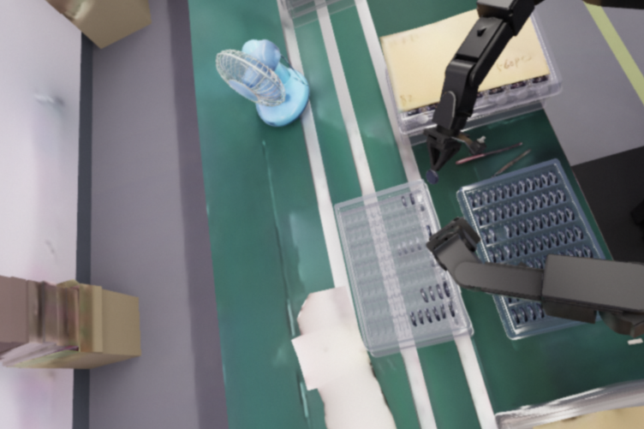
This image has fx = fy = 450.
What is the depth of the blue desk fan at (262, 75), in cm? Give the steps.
Real span ≈ 30.0 cm
Opposite edges: (238, 50), (300, 114)
Span in pixels = √((300 − 238)² + (114 − 50)²) = 89 px
Depth = focal length × real span / span in pixels = 450 × 30.0 / 89 = 151.7 cm
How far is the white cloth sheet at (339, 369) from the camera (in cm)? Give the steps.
Real span ≈ 19.4 cm
Opposite edges: (305, 382), (369, 359)
Span in pixels = √((369 − 305)² + (382 − 359)²) = 68 px
Depth = focal length × real span / span in pixels = 450 × 19.4 / 68 = 128.4 cm
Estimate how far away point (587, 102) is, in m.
2.033
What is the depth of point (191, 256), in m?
2.414
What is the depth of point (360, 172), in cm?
143.5
